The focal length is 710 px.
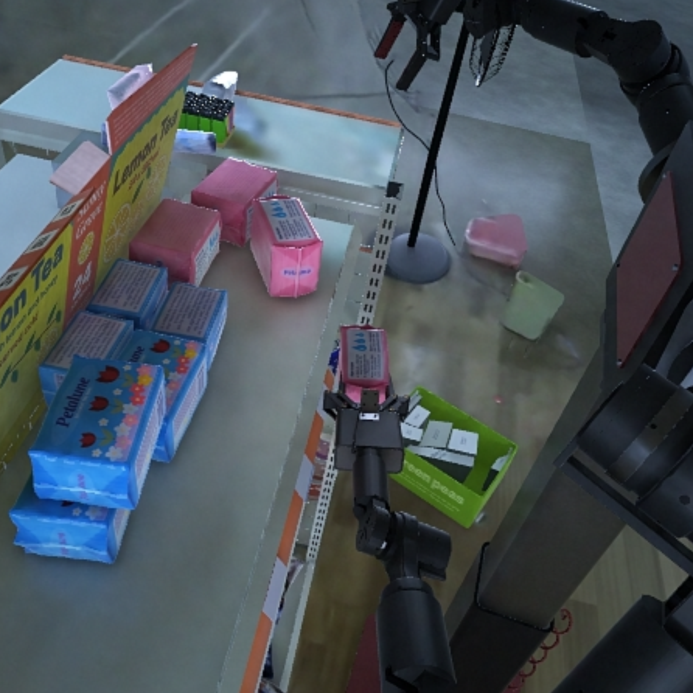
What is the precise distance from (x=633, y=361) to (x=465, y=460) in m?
1.63

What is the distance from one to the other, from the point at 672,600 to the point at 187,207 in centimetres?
85.0

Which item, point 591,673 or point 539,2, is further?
point 539,2

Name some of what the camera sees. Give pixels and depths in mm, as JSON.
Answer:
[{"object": "stacked blue pack", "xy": [97, 404], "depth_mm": 699}, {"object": "pink pad pack", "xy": [289, 240], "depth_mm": 1042}, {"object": "white shelf structure", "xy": [381, 250], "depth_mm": 1299}]

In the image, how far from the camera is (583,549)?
1.17 meters

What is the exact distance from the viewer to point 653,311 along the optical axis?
802 millimetres

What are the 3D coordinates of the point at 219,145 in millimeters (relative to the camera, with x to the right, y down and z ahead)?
(-232, -369, 1292)

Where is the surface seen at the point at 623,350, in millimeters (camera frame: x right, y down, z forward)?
(339, 5, 869)

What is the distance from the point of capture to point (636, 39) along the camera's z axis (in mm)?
1084

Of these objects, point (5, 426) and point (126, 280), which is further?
point (126, 280)

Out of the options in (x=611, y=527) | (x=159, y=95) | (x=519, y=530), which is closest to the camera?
(x=159, y=95)

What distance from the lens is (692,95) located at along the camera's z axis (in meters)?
1.05

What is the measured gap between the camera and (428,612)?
71.1 cm

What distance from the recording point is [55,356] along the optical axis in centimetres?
84.5

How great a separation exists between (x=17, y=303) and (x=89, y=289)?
0.24m

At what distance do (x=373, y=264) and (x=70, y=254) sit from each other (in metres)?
0.64

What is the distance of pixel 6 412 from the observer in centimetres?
79.4

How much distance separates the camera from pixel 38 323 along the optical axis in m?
0.78
